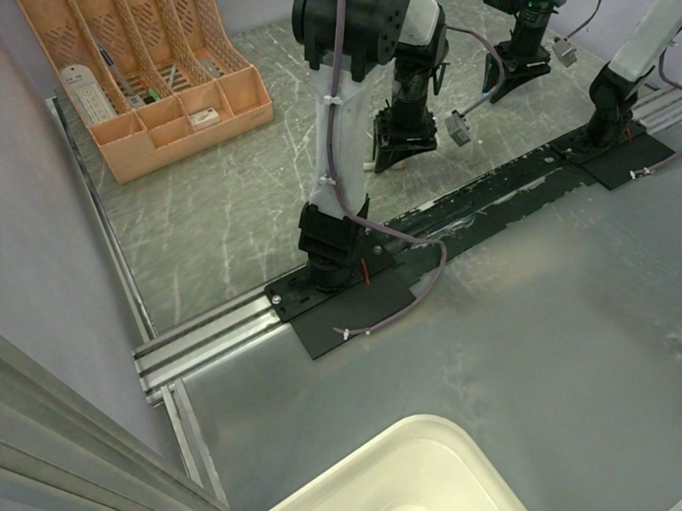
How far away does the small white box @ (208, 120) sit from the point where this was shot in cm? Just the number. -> 89.3
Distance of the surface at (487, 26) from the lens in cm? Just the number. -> 116.0
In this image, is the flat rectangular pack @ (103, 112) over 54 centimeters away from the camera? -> Yes
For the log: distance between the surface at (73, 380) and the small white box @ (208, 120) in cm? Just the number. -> 62.1
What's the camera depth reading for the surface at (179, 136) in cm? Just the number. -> 88.3
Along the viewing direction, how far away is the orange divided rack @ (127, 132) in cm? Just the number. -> 84.9
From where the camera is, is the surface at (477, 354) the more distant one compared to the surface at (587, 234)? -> No
